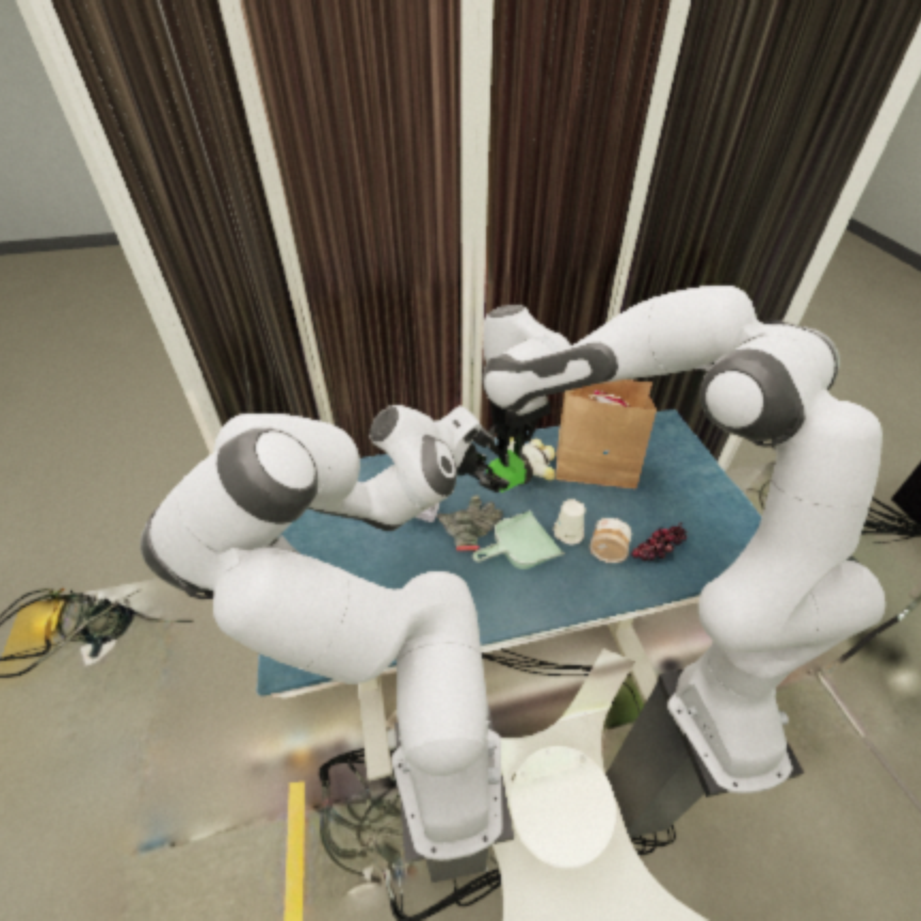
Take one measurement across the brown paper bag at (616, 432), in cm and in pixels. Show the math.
Physical span: about 20.6 cm
Endpoints: (561, 426), (650, 436)
Apparent span = sqrt((650 - 561)^2 + (436 - 426)^2) = 90 px
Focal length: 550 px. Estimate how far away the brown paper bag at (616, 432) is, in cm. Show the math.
Depth = focal length * physical span / apparent span = 550 * 20.6 / 90 = 125.9 cm
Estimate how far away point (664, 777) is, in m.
1.12
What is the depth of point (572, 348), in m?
0.81
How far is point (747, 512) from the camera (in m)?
1.36
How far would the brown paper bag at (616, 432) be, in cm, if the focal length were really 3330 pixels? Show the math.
Depth = focal length * physical span / apparent span = 3330 * 20.6 / 90 = 762.2 cm
